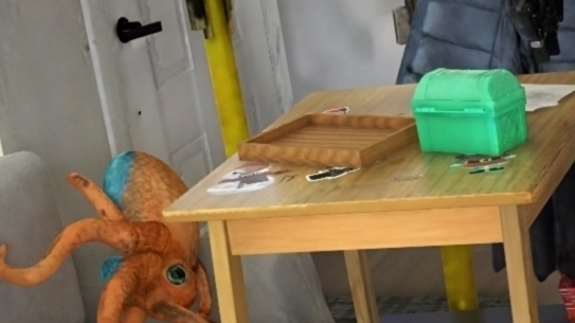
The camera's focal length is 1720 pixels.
From the camera's viewpoint, the farther of the wooden tray wall at <308, 150> and the yellow barrier post at <215, 7> is the yellow barrier post.
Taking depth into account, the spot at <169, 227> and the green toy chest at <441, 106> are 1.15 m apart.
Looking at the spot at <468, 6> and the green toy chest at <441, 106>, the one further back is the spot at <468, 6>.
